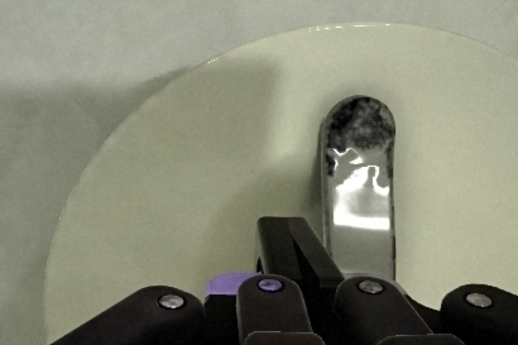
(1) Operator question: is the surface at (3, 82) to the gripper's left in this view? (yes/no)
Solution: Yes
(2) Along the line the hand is pointing, how far ahead of the fingertips does the surface at (3, 82) lie? Report lengths in mm.
Solution: 168
